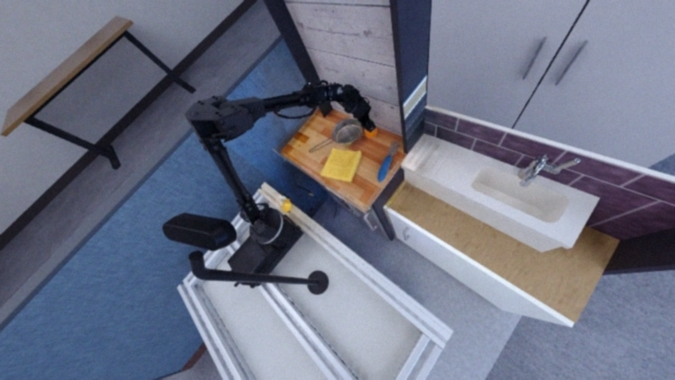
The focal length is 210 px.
measured distance the yellow cloth at column 344, row 162 to the fork at column 387, row 159 (cm) = 13
nearest pick (the silver metal pan at column 349, row 133, the spot at column 395, row 10) = spot at column 395, row 10
the spot at column 256, row 352 depth (from camera) (cm) = 55
distance from the silver metal pan at column 349, row 133 to the spot at column 468, row 148 (cm) = 35
the spot at column 653, row 142 to the spot at column 68, row 332 straight line (cm) = 196
Distance (the spot at column 286, row 47, the spot at column 395, row 10) (cm) = 49
viewer distance to the yellow cloth at column 344, row 162 (cm) = 64
